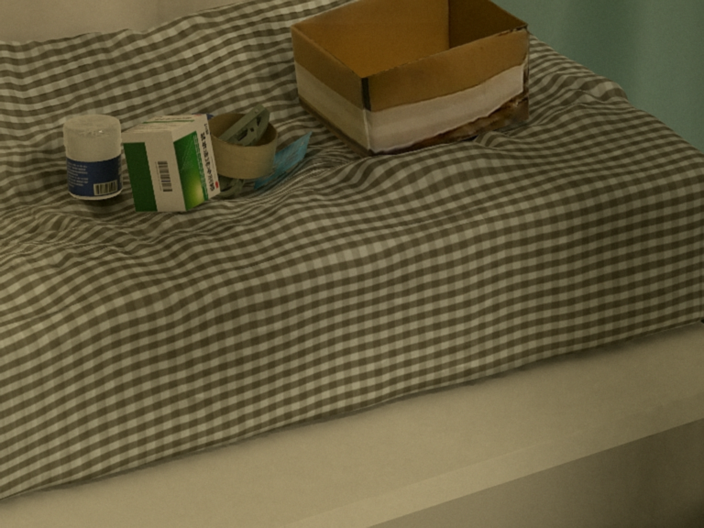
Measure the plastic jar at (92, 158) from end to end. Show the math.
Physical size ≈ 9.6 cm
Edges: (91, 114), (94, 199)
Size in pixels = √((94 − 91)² + (199 − 114)²) = 85 px
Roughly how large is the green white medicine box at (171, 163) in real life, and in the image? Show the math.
Physical size ≈ 9.5 cm
Edges: (128, 171), (213, 156)
Size in pixels = √((213 − 128)² + (171 − 156)²) = 86 px
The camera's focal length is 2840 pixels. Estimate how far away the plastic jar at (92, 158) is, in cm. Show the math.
Distance from the camera = focal length × physical size / size in pixels = 2840 × 9.6 / 85 = 320.8 cm
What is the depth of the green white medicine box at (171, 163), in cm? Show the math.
Distance from the camera = focal length × physical size / size in pixels = 2840 × 9.5 / 86 = 313.7 cm
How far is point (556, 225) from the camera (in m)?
3.052
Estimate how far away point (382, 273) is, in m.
2.974
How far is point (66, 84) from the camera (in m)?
3.297
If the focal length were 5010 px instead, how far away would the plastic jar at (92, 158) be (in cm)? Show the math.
Distance from the camera = focal length × physical size / size in pixels = 5010 × 9.6 / 85 = 565.8 cm
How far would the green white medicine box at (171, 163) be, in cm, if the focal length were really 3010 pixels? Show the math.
Distance from the camera = focal length × physical size / size in pixels = 3010 × 9.5 / 86 = 332.5 cm
